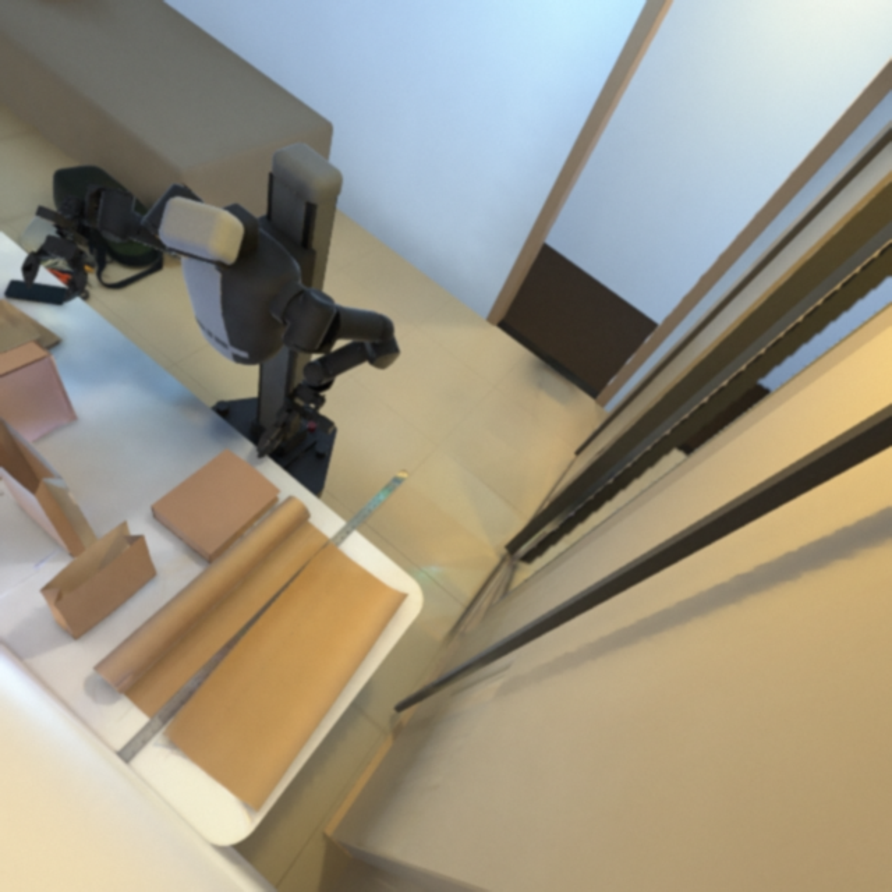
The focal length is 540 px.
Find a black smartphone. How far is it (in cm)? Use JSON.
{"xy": [52, 291], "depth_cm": 176.5}
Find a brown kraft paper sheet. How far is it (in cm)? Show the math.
Location: (340, 616)
Opposite edges: (241, 639), (333, 703)
Size in the image = √((333 − 241)² + (703 − 639)²) = 112 px
Actual size ≈ 28.1 cm
Depth = focal length × actual size / size in the image = 540 × 28.1 / 112 = 135.5 cm
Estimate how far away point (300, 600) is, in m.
1.472
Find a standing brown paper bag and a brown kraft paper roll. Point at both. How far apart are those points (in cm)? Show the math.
Standing brown paper bag: pixel (78, 581), depth ≈ 123.5 cm
Brown kraft paper roll: pixel (226, 583), depth ≈ 138.8 cm
Offset in the image plane ≈ 27.8 cm
Depth offset = 138.8 − 123.5 = 15.3 cm
Straight-line distance = √(offset in the image plane² + depth offset²) = √(27.8² + 15.3²) = 31.7 cm
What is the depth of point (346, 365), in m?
1.645
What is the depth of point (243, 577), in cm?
142.8
